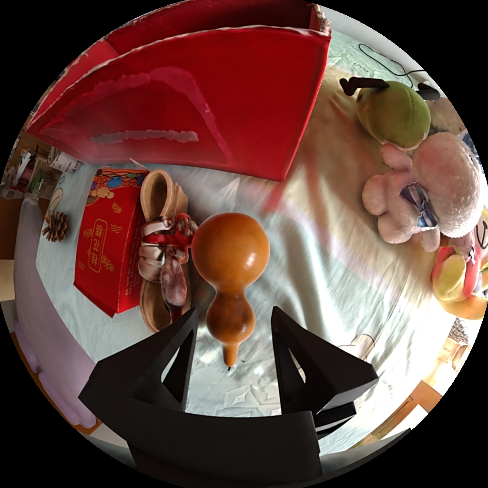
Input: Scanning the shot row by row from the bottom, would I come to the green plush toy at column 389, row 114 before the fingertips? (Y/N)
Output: N.
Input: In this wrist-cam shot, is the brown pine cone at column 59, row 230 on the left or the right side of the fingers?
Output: With respect to the fingers, the brown pine cone at column 59, row 230 is located on the left.
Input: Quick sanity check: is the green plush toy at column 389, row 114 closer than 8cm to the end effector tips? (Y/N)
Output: N
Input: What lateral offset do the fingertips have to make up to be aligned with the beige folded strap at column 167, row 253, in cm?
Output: To be in line with the beige folded strap at column 167, row 253, the fingertips should slide 4.3cm left.
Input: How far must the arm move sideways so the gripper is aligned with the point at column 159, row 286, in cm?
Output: For the fingers to line up with the point at column 159, row 286, the hand should shift 6.3cm left.
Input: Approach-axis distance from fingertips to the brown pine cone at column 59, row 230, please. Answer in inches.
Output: Measured along the approach axis, the fingertips are short of the brown pine cone at column 59, row 230 by 2.6in.
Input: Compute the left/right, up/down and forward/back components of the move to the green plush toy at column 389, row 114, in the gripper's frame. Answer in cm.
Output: In the end effector's frame, the offset from the fingertips to the green plush toy at column 389, row 114 is 11.3cm right, 14.7cm up and 1.0cm forward.
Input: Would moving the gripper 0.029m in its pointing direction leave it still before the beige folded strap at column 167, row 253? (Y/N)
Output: N
